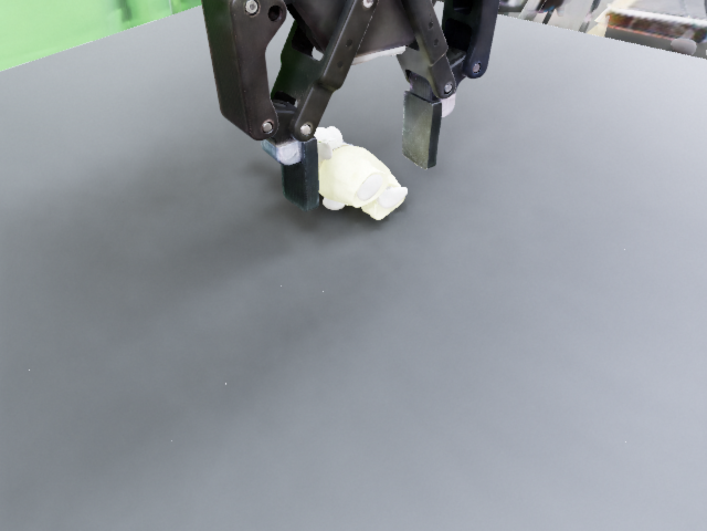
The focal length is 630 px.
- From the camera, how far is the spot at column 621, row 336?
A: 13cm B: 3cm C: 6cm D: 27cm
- D
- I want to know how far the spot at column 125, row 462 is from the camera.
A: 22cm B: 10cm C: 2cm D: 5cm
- A
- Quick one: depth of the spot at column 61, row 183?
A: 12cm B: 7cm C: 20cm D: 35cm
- D
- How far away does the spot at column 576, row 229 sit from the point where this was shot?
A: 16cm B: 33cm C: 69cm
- B
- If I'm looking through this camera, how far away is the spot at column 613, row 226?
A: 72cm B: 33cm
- B
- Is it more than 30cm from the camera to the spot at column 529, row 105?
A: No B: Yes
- B
